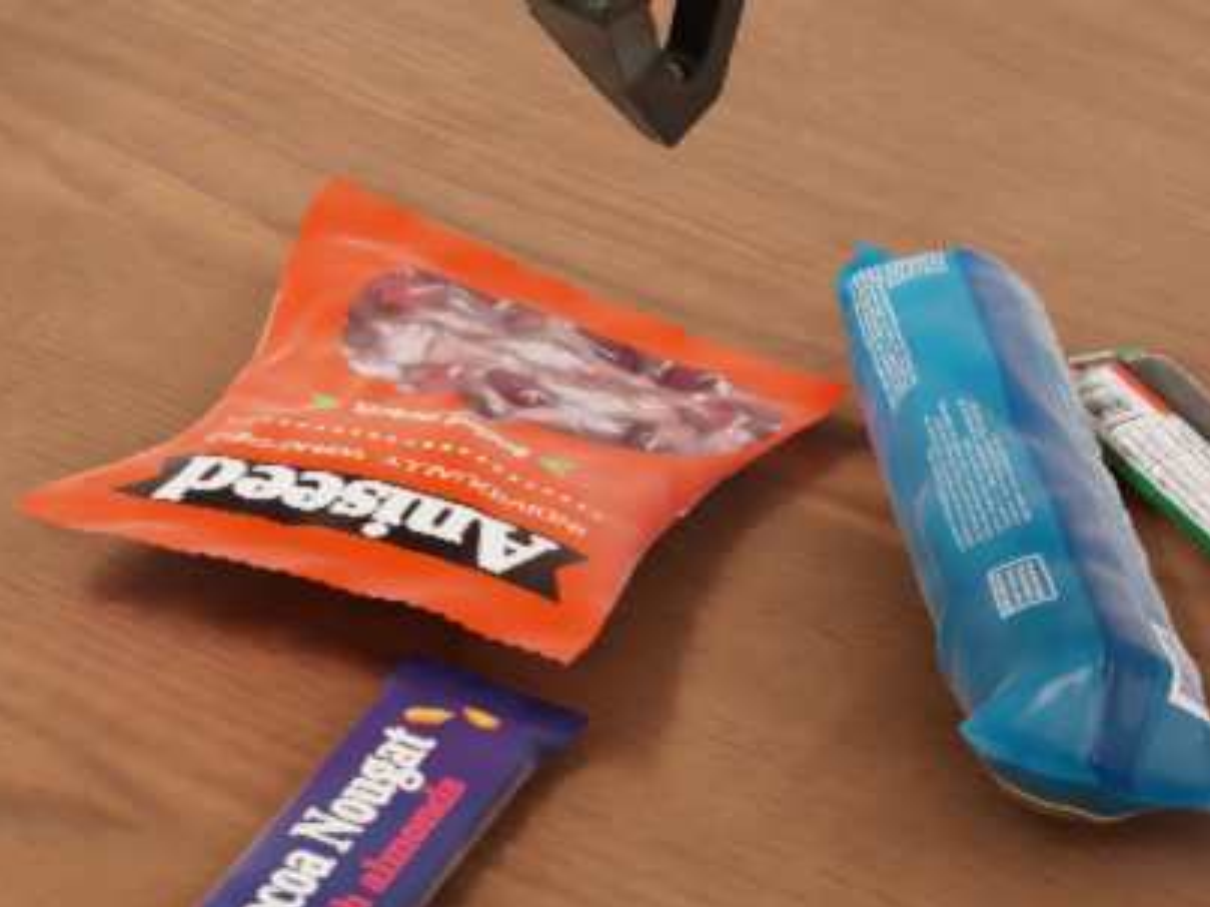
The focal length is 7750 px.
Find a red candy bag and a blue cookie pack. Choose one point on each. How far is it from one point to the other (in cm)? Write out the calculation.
Red candy bag: at (370, 455), depth ≈ 146.8 cm
Blue cookie pack: at (1022, 442), depth ≈ 148.9 cm
Offset in the image plane ≈ 12.5 cm
Depth offset = 148.9 − 146.8 = 2.1 cm
Distance = √(offset in the image plane² + depth offset²) = √(12.5² + 2.1²) = 12.7 cm
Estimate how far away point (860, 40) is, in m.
1.693
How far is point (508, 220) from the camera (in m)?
1.608
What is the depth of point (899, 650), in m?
1.492
